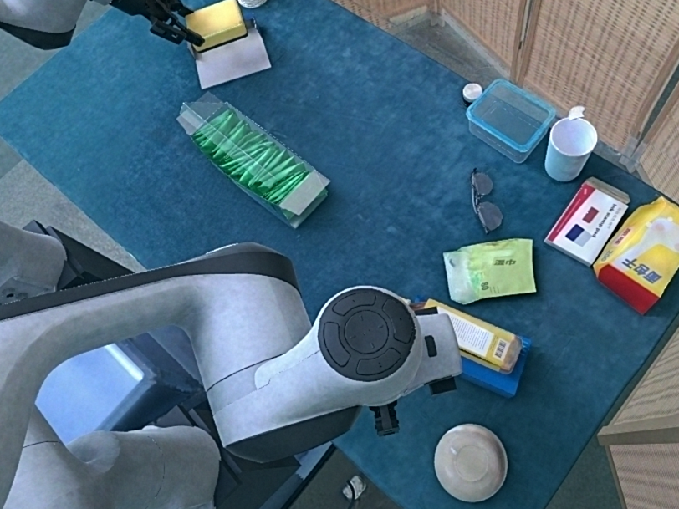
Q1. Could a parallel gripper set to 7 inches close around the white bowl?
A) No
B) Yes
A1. B

